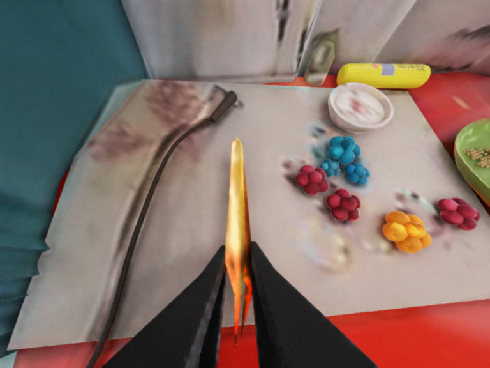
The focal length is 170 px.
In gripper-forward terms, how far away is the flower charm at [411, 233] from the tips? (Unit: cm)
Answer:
1.3
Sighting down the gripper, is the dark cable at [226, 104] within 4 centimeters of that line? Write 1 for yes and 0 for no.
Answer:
0
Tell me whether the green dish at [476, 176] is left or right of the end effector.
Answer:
right
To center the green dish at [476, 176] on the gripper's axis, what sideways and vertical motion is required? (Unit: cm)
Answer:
right: 20.5 / up: 3.1
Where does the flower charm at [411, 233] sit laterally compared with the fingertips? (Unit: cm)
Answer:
right: 12.5
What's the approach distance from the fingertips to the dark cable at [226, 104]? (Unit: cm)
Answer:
11.2
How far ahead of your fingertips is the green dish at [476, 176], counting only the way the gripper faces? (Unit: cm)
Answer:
5.0
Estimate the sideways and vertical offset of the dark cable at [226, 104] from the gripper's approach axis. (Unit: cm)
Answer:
left: 1.3 / up: 8.9
